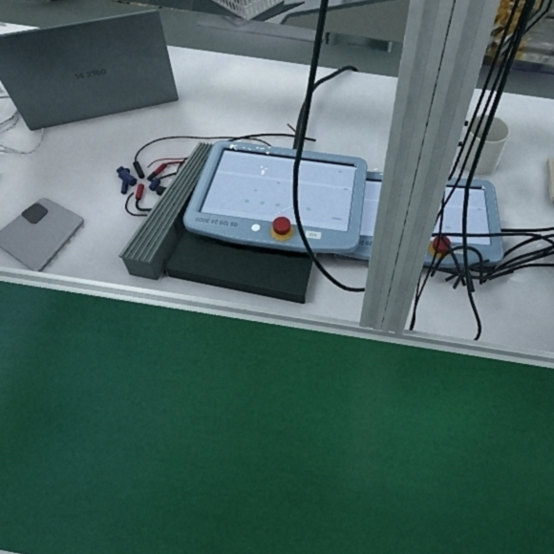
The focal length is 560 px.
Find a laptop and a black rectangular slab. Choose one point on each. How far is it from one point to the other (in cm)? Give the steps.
Laptop: at (43, 77), depth ≈ 106.2 cm
Black rectangular slab: at (271, 278), depth ≈ 94.3 cm
Gap across the image ≈ 59.0 cm
Depth gap = 106.2 - 94.3 = 11.9 cm
Total distance = √(gap across the image² + depth gap²) = √(59.0² + 11.9²) = 60.2 cm
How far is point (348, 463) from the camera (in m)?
0.532
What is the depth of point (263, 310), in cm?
62.5
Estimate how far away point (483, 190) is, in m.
1.052
